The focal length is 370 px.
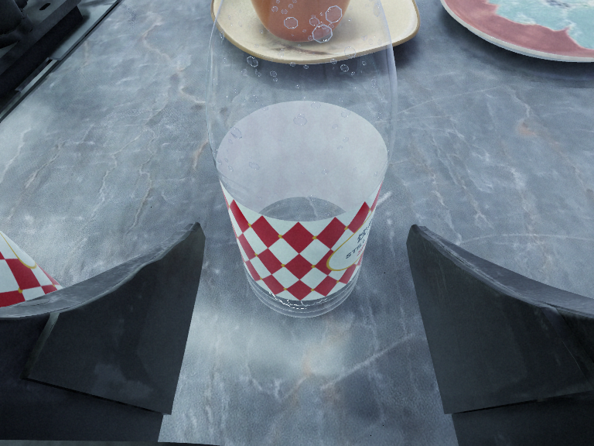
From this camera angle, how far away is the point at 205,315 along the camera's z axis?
0.216 meters

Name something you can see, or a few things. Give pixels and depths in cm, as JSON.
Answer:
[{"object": "clear bottle", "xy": [303, 254], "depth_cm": 12.8}]

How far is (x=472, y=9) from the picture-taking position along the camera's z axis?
40.5cm

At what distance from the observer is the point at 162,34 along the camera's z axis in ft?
1.302

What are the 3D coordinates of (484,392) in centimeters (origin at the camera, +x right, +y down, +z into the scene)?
(4.6, 4.1, 8.9)

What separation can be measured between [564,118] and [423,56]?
0.451 feet

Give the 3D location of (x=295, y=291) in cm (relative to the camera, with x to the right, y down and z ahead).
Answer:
(-0.1, 2.9, 15.3)

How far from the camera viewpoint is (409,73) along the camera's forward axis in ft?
1.146

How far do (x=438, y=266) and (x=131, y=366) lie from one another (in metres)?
0.093

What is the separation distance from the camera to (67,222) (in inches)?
10.09

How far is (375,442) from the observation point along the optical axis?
0.178m

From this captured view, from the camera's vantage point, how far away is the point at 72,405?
7.3cm

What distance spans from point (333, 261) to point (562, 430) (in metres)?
0.083

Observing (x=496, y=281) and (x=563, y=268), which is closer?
(x=496, y=281)

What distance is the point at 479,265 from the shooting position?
0.325 feet

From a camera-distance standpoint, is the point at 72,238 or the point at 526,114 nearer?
the point at 72,238

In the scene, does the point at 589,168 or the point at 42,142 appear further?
the point at 42,142

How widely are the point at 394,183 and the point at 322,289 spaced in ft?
0.476
